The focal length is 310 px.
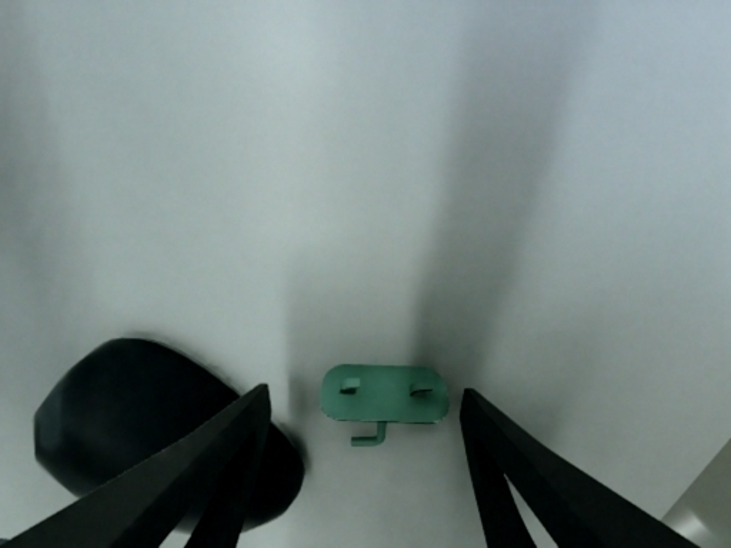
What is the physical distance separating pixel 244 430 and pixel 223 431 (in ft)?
0.042

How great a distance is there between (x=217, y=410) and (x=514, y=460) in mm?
101

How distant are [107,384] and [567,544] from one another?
127 mm

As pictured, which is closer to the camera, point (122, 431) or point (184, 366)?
point (122, 431)

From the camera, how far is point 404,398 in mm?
110

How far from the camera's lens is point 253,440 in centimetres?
9.3

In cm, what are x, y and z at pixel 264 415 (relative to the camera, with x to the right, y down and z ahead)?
(-3.3, 4.7, 10.1)

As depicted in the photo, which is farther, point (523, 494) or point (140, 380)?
point (140, 380)

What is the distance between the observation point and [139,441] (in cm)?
9.6

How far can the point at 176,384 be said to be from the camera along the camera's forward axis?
10.9 centimetres

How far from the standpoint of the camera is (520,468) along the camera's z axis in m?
0.067

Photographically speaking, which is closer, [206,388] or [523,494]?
[523,494]

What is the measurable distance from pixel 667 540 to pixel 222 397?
0.125 m

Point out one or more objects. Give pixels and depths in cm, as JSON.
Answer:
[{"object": "green hook assembly", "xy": [396, 390], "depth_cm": 11.2}]

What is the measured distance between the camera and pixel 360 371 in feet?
0.390

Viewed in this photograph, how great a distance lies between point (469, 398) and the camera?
98 millimetres

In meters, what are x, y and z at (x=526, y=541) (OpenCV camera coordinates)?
(0.041, 0.068, 0.077)

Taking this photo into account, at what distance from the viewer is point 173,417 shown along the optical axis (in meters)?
0.103
